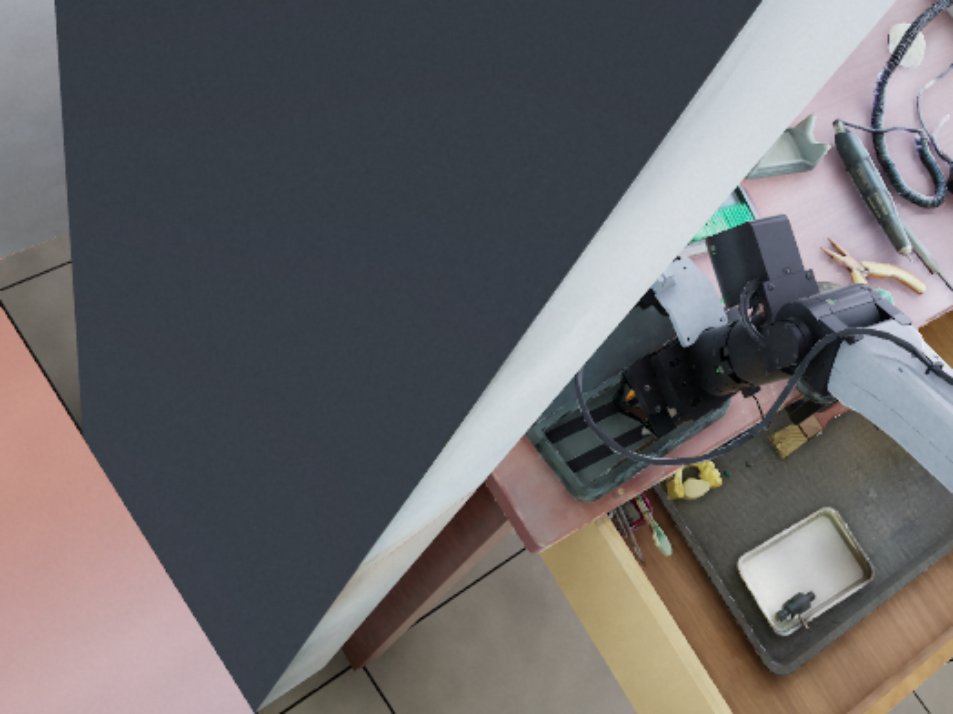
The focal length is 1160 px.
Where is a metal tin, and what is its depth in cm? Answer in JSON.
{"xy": [804, 565], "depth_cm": 126.7}
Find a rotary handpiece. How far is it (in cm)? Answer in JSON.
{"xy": [859, 175], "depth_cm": 128.6}
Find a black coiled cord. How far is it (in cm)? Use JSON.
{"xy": [926, 202], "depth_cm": 131.8}
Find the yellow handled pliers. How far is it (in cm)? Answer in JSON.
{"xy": [895, 271], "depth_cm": 126.1}
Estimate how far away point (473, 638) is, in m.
1.861
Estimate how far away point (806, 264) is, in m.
1.234
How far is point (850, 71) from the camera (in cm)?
138.5
